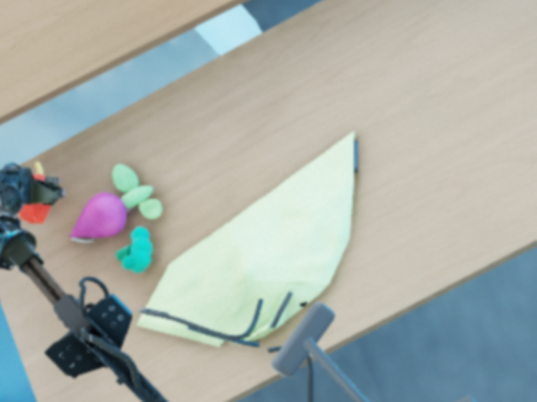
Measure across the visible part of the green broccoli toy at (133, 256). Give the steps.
Physical span ≈ 5.2 cm
Opposite edges: (124, 269), (149, 236)
Span in pixels = sqrt((149 - 124)^2 + (269 - 236)^2) = 41 px
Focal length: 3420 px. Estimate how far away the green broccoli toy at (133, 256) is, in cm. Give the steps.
Depth = focal length * physical span / span in pixels = 3420 * 5.2 / 41 = 433.8 cm
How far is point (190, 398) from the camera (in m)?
4.19
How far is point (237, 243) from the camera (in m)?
4.20
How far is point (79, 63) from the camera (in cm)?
429.7
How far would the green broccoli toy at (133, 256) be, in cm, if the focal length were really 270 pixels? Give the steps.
Depth = focal length * physical span / span in pixels = 270 * 5.2 / 41 = 34.2 cm
